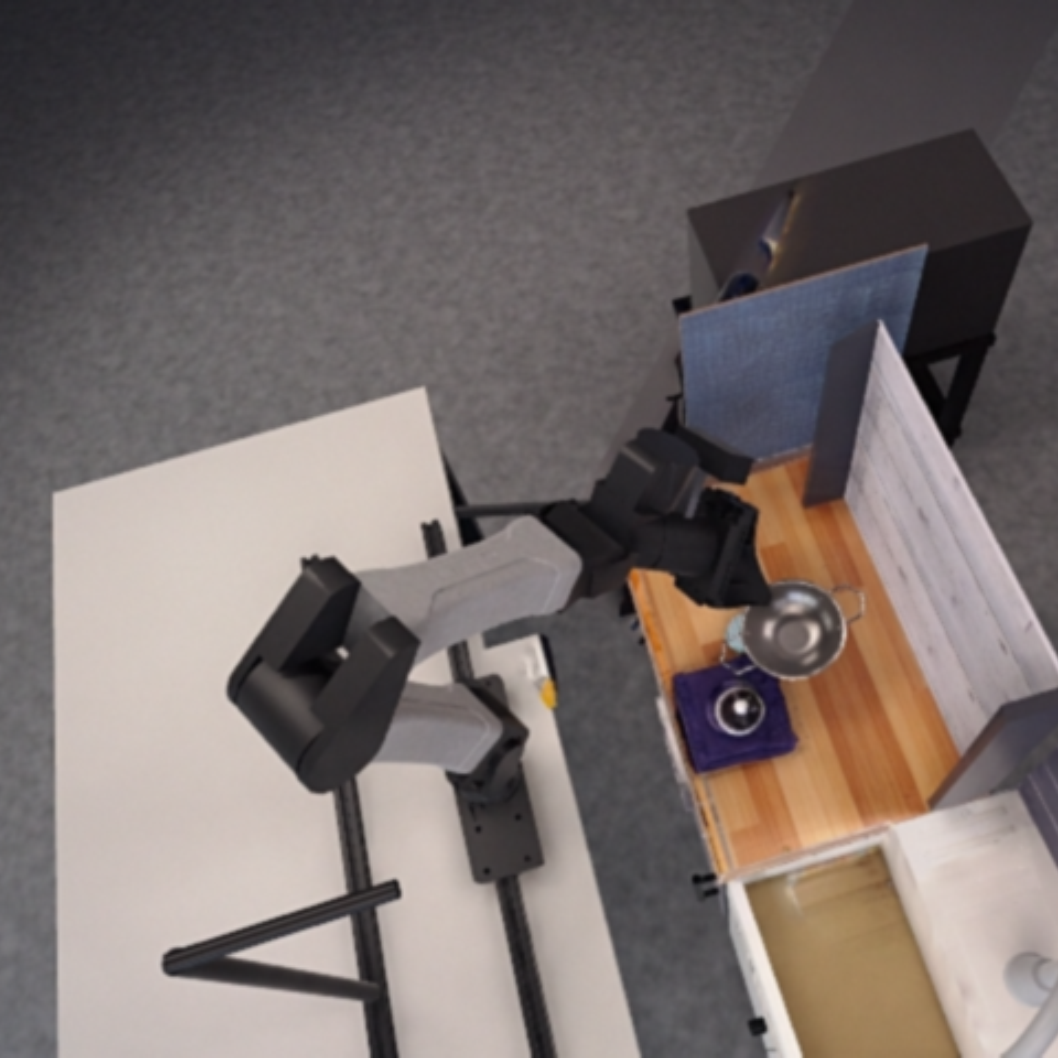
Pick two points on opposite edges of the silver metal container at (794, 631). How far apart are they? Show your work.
Actual span ≈ 9.6 cm
Opposite edges: (787, 678), (797, 579)
Span in the image = √((797 − 787)² + (678 − 579)²) = 100 px
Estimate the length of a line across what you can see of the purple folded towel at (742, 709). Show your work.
Actual span ≈ 10.8 cm
Opposite edges: (678, 727), (784, 699)
Span in the image = √((784 − 678)² + (727 − 699)²) = 110 px
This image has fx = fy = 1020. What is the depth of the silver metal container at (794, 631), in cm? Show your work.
Distance = focal length × actual span ÷ span in the image = 1020 × 9.6 ÷ 100 = 97.9 cm
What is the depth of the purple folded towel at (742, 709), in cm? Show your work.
Distance = focal length × actual span ÷ span in the image = 1020 × 10.8 ÷ 110 = 100.1 cm
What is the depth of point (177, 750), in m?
1.077
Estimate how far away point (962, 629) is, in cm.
86.8
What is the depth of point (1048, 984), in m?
0.819
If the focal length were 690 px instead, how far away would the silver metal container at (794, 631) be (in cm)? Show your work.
Distance = focal length × actual span ÷ span in the image = 690 × 9.6 ÷ 100 = 66.2 cm
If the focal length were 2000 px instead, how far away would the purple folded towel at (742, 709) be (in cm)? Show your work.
Distance = focal length × actual span ÷ span in the image = 2000 × 10.8 ÷ 110 = 196.4 cm
